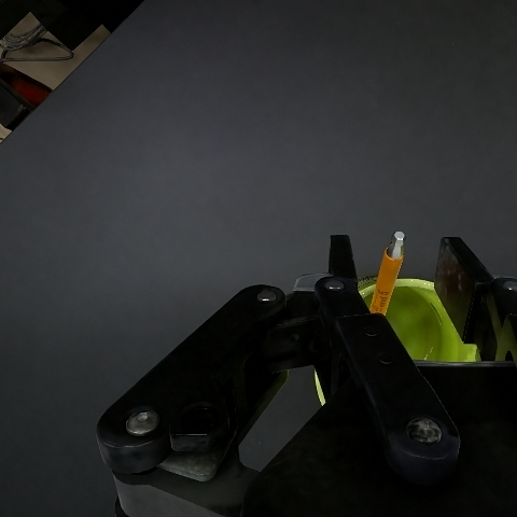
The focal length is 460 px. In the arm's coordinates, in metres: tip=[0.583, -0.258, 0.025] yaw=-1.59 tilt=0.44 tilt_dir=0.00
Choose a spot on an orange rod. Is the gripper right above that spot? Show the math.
Orange rod: pixel (387, 268)
Where the gripper would land: (386, 260)
Offset right in the picture ≈ 0.001 m
Offset up in the picture ≈ -0.003 m
Picture right, in the arm's axes = (cos(yaw), sin(yaw)) = (cos(-1.59), sin(-1.59)) = (-0.019, -1.000)
Picture up, in the arm's axes = (-sin(yaw), cos(yaw)) = (1.000, -0.019)
Move = offset right · picture right + offset up · picture up = 0.001 · (-0.019, -1.000) + (-0.003) · (1.000, -0.019) = (-0.003, -0.001) m
Goal = tip + move = (0.583, -0.258) + (-0.003, -0.001) = (0.580, -0.259) m
Length of the move = √((-0.003)² + (-0.001)²) = 0.003 m
Lined up (within 0.02 m)? 0.003 < 0.02, so yes
